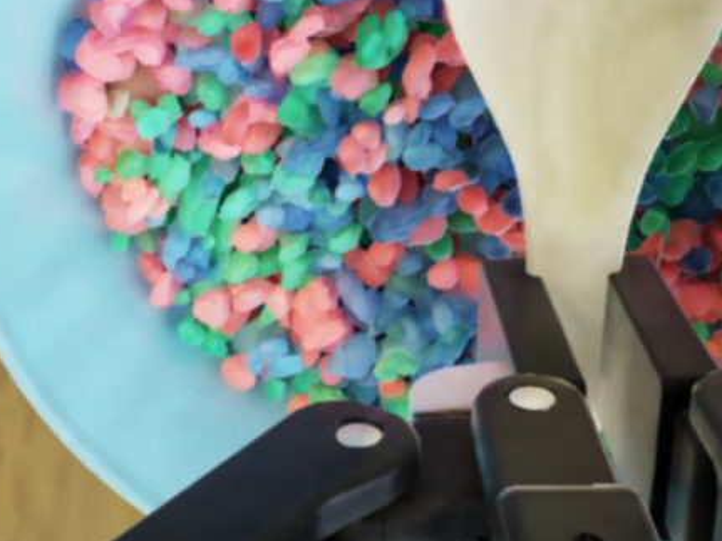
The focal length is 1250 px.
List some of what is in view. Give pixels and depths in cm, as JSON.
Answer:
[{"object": "red stone", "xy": [424, 64], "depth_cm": 20.3}]

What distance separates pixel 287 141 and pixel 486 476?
0.109 metres

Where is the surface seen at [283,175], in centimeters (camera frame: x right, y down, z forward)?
(-1.3, -1.6, 21.5)

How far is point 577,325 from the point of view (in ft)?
0.537

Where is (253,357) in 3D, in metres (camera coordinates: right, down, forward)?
(-0.020, 0.016, 0.232)

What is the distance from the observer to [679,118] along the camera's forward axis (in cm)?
21.5

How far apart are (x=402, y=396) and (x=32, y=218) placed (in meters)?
0.078

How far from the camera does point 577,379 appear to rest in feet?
0.445

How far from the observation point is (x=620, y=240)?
0.160m

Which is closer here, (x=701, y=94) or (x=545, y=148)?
(x=545, y=148)

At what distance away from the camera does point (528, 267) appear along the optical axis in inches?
6.36

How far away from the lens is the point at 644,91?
156mm

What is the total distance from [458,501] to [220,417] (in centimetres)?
11.9

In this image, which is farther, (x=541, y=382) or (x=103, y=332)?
(x=103, y=332)

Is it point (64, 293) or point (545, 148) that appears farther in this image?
point (64, 293)

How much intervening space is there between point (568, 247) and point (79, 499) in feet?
0.610

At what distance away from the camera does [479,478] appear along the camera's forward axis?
0.405ft

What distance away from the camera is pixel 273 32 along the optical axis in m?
0.207
